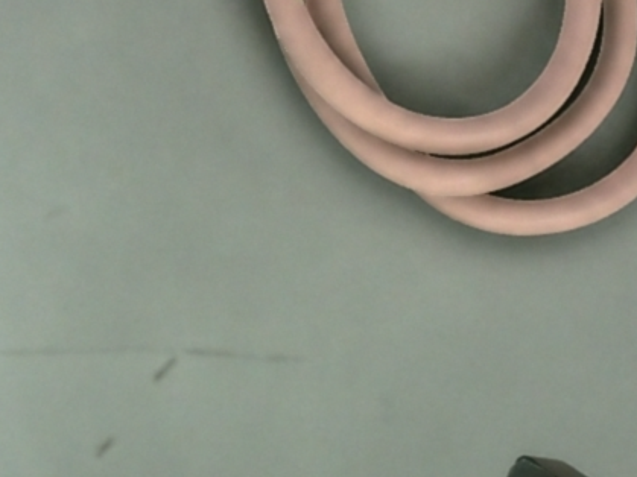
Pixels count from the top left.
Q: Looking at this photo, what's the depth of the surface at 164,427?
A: Roughly 244 mm
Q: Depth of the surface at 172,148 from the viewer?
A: Roughly 258 mm
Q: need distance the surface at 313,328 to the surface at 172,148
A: Roughly 47 mm
